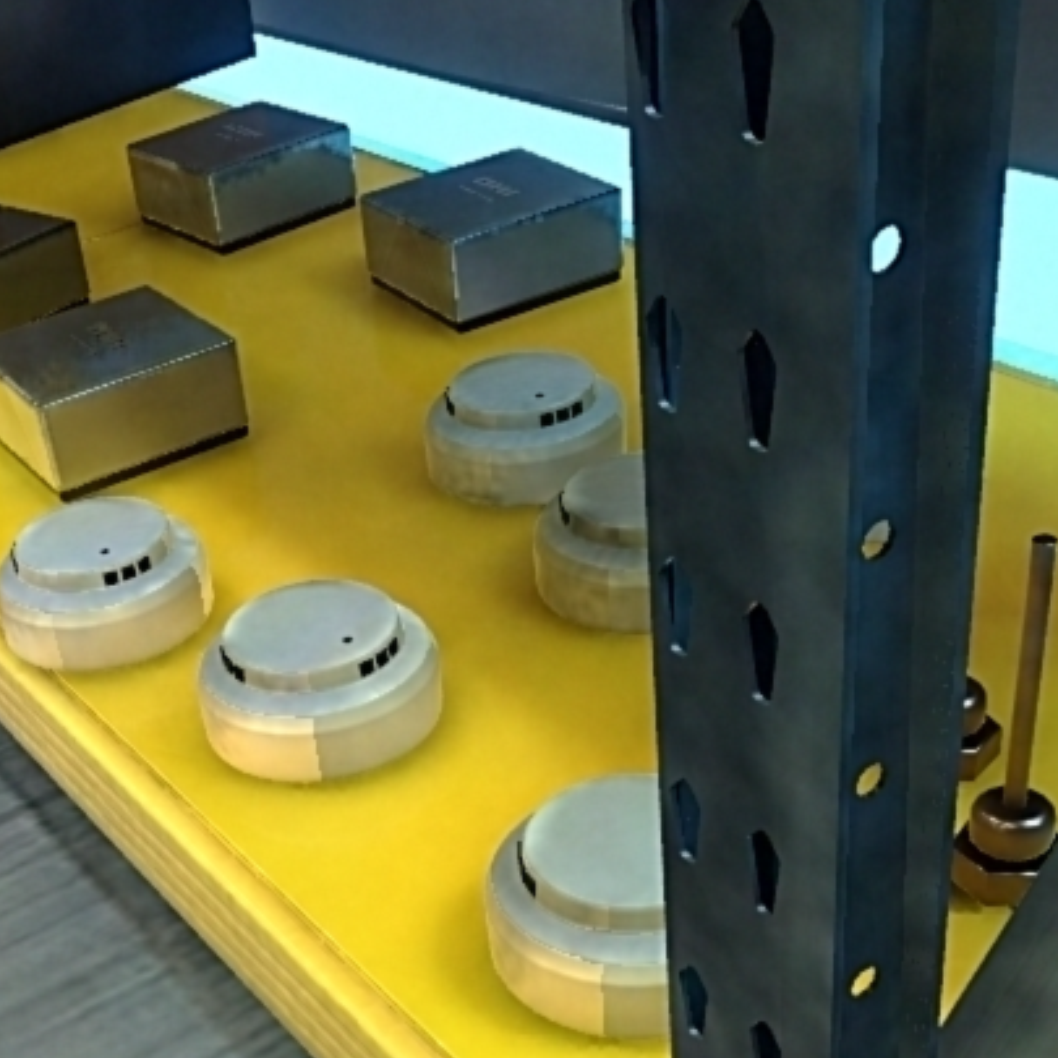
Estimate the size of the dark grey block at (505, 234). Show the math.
Actual size: about 15.4 cm
Opposite edges: (371, 276), (621, 199)
Size in pixels = sqrt((621 - 371)^2 + (276 - 199)^2) = 262 px
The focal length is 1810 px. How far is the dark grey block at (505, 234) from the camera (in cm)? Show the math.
Depth = focal length * actual size / size in pixels = 1810 * 15.4 / 262 = 106.4 cm
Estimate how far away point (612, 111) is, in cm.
158.4
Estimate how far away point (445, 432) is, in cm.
85.5
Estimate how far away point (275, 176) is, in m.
1.178
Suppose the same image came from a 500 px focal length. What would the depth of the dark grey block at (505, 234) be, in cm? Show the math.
Depth = focal length * actual size / size in pixels = 500 * 15.4 / 262 = 29.4 cm
